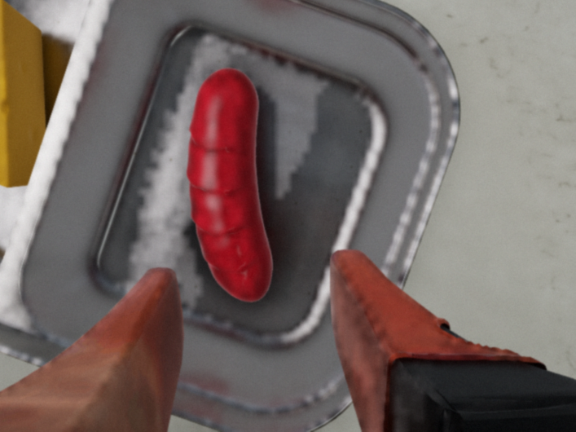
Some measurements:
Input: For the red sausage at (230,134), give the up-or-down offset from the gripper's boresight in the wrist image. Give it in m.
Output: 0.017 up
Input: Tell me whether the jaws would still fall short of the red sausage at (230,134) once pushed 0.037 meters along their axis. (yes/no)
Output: Yes
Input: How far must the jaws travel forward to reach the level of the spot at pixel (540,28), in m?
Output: 0.118
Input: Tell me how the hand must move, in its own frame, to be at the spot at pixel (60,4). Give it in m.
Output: 0.084 to the left, 0.063 up and 0.134 forward
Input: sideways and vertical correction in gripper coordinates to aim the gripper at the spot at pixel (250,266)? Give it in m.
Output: 0.001 to the left and 0.031 down
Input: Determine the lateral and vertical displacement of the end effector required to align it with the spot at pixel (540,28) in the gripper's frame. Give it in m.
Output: 0.127 to the right and 0.054 up
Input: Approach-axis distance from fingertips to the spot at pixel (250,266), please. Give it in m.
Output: 0.063
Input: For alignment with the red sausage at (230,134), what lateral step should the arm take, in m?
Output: 0.008 to the left
